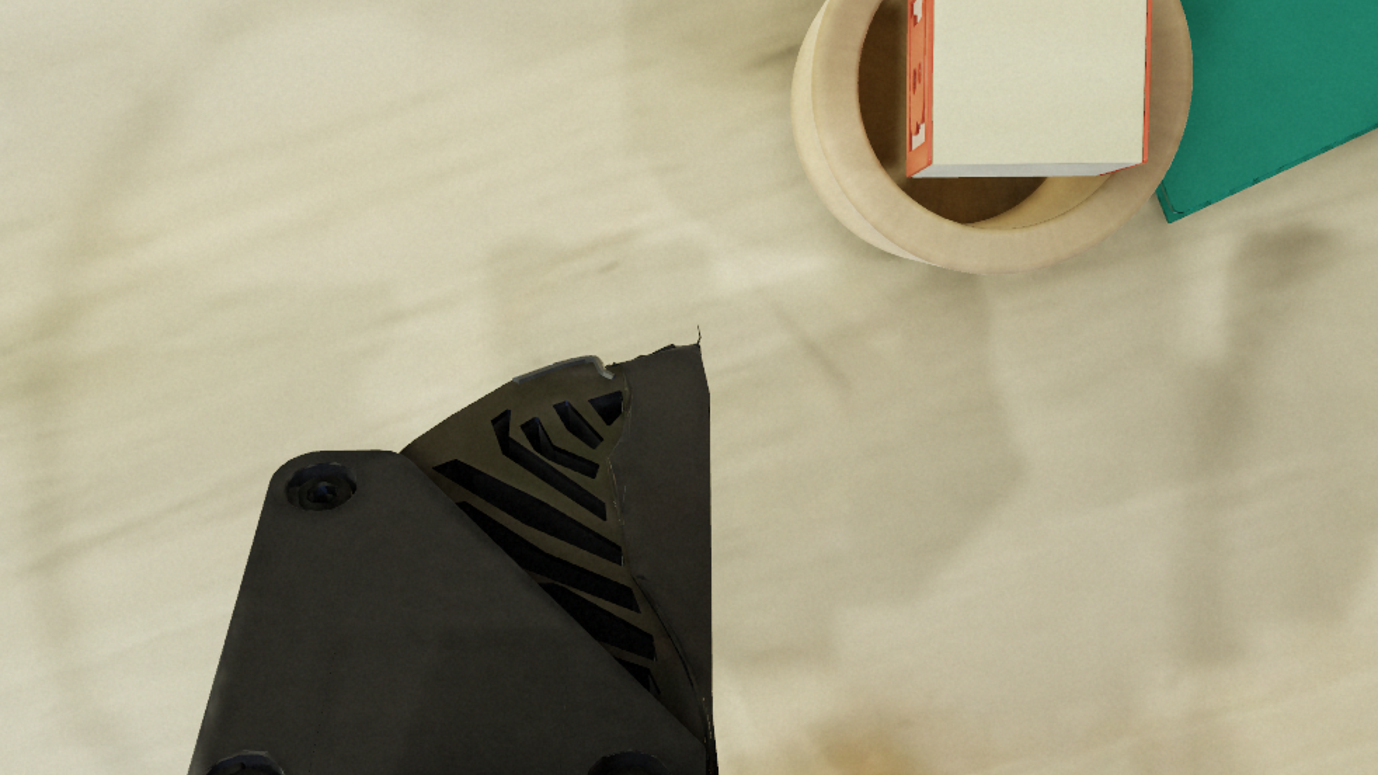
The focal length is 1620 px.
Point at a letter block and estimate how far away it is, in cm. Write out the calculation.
Pixel: (977, 58)
Edges: (906, 60), (1150, 60)
Size in the image = 1150 - 906 = 244 px
Physical size ≈ 3.6 cm
Depth = focal length × physical size / size in the image = 1620 × 3.6 / 244 = 23.9 cm
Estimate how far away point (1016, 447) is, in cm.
31.5
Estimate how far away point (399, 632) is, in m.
0.14
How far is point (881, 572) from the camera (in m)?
0.32
